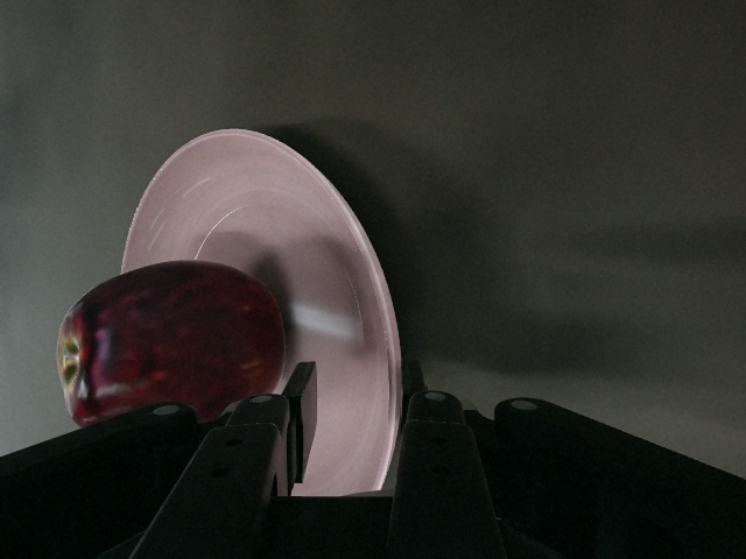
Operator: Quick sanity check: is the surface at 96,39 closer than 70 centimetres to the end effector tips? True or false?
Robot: true
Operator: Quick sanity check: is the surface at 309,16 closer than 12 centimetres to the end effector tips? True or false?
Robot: false
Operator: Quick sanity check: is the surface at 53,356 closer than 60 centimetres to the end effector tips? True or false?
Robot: true
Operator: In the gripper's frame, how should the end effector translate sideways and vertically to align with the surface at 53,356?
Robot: 31.5 centimetres to the left, then 5.9 centimetres down
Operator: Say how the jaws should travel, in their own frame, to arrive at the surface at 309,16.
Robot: 2.4 centimetres to the left, then 15.2 centimetres up, then 5.7 centimetres forward
